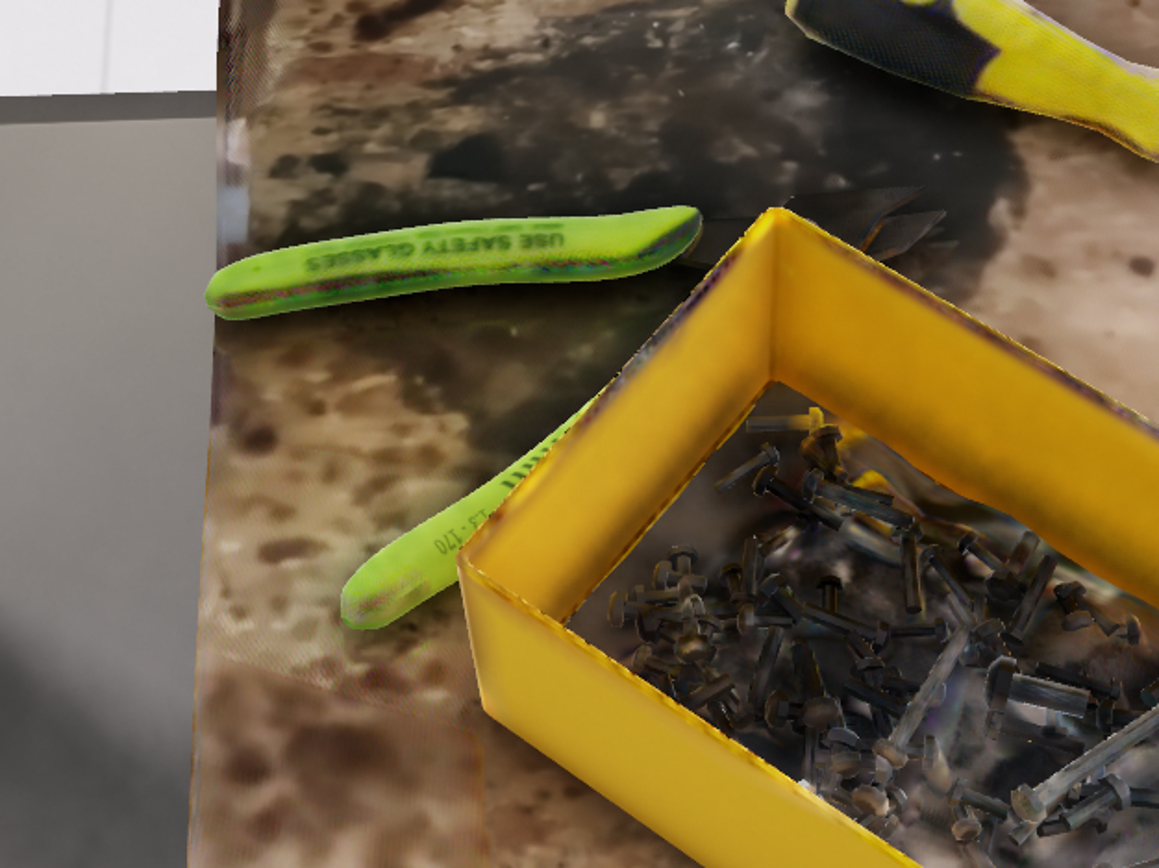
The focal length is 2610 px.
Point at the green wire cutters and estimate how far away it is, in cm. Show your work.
Location: (515, 252)
Opposite edges: (477, 220), (484, 284)
Size in pixels = sqrt((484 - 477)^2 + (284 - 220)^2) = 64 px
Physical size ≈ 1.3 cm
Distance from the camera = focal length * physical size / size in pixels = 2610 * 1.3 / 64 = 53.0 cm
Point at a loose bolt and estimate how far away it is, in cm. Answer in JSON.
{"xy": [893, 754], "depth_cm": 42.3}
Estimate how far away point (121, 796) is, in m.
1.048
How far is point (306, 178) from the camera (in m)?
0.518
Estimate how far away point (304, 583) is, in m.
0.468
